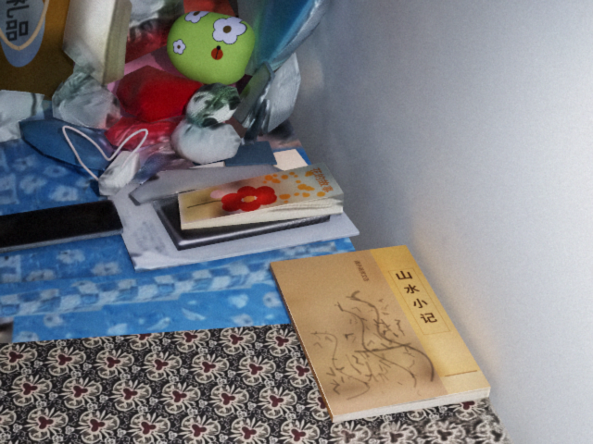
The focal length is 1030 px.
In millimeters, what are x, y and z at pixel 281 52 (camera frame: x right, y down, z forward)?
(-21, -239, 1438)

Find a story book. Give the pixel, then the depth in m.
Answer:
(225, 204), 1.271 m

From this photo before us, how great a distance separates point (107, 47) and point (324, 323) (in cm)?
57.7

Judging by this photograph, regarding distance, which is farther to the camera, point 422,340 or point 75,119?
point 75,119

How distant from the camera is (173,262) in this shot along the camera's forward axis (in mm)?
1210

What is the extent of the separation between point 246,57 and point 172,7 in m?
0.178

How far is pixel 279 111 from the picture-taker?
140.3 cm

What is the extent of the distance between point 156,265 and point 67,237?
0.118 meters

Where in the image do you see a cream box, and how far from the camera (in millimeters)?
[88, 46], 1444 millimeters

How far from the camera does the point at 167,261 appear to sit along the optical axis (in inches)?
47.66

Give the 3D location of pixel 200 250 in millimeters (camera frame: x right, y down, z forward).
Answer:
(-115, 34, 1232)

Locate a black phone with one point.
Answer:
(93,215)

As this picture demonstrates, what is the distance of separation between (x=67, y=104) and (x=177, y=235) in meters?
0.303

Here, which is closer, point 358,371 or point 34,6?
point 358,371

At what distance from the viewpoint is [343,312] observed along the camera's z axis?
1.136m

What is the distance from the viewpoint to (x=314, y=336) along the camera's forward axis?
110.3 centimetres

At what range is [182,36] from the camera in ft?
4.839

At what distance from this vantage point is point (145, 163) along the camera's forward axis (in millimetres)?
1368

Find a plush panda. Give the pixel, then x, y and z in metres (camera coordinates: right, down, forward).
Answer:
[204,129], at (-0.124, -0.126, 1.382)

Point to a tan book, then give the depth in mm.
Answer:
(398, 322), 1124 mm

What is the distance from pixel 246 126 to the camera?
1379 mm

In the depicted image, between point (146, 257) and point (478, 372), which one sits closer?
point (478, 372)
